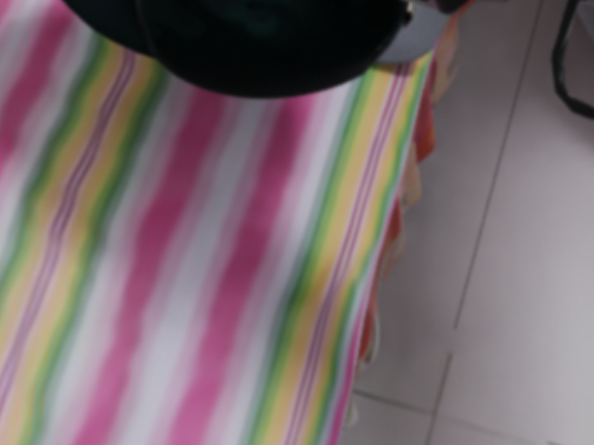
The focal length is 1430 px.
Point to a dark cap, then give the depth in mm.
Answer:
(236,33), 949 mm

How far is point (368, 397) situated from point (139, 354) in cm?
58.5

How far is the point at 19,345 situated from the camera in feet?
3.554

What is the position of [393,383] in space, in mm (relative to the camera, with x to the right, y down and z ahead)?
(109, 182, 1635)

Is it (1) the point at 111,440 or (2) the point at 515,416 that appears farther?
(2) the point at 515,416

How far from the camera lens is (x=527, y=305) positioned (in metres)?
1.674

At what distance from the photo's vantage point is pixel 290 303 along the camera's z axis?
1.117 meters

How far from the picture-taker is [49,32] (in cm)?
120.6

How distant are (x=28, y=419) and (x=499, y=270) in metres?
0.769

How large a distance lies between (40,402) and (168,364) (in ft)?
0.330

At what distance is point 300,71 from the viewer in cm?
97.1

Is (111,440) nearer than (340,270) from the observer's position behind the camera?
Yes

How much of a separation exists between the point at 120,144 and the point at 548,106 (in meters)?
0.761

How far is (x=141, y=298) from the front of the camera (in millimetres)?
1104

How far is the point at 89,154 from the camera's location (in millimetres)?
1155

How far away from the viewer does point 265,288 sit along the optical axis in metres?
1.117

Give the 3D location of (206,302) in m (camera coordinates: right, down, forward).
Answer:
(-0.070, 0.062, 1.106)

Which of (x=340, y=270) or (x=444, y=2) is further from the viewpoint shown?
(x=340, y=270)
